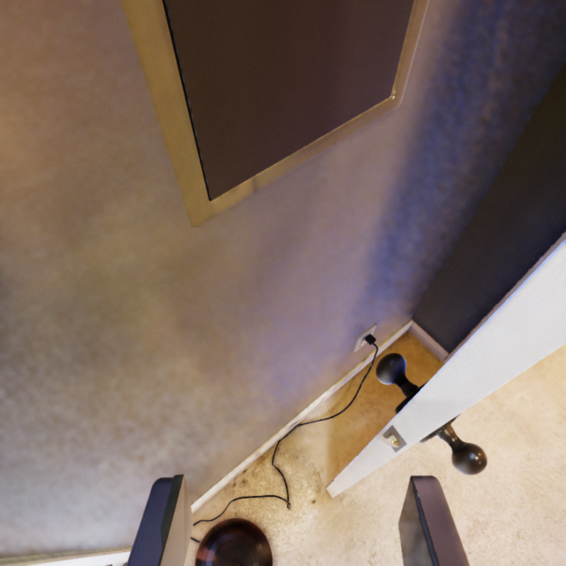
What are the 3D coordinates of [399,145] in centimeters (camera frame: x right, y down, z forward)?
(14.1, -16.6, 49.3)

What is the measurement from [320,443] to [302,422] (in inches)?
3.40

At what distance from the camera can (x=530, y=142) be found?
79.1 centimetres

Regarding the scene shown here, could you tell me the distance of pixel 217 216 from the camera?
0.359 m

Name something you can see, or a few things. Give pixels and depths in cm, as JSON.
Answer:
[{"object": "white door", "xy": [505, 346], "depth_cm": 24.4}]

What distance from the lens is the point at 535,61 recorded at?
59.0 cm

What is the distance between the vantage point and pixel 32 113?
206 mm

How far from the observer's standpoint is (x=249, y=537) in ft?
3.844

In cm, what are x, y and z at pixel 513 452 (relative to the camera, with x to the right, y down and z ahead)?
(74.4, 54.6, 131.8)

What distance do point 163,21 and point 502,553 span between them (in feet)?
4.931

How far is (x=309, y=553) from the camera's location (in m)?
1.180

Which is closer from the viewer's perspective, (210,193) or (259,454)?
(210,193)

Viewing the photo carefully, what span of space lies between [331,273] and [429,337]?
0.961 metres

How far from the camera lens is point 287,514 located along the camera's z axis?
4.040 ft

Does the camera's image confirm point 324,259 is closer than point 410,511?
No

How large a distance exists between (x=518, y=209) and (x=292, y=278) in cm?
62.8

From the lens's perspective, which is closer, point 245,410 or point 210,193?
point 210,193

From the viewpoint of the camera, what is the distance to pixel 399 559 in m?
1.171
